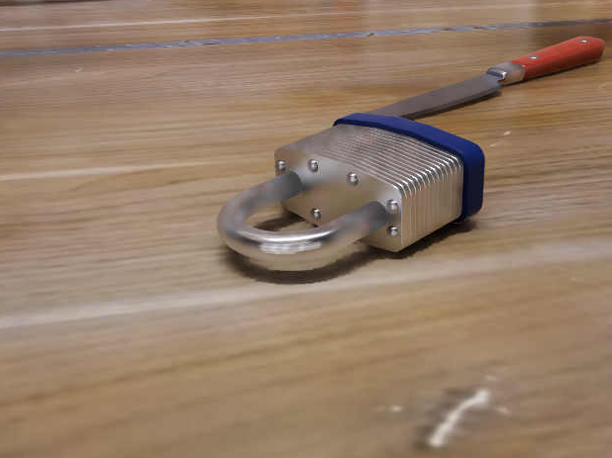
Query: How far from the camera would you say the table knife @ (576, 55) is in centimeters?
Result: 42.4 centimetres
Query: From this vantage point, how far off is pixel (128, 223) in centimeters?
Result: 23.6 centimetres
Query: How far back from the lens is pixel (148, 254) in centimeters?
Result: 21.5 centimetres
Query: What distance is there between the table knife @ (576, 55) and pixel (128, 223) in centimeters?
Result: 29.6 centimetres
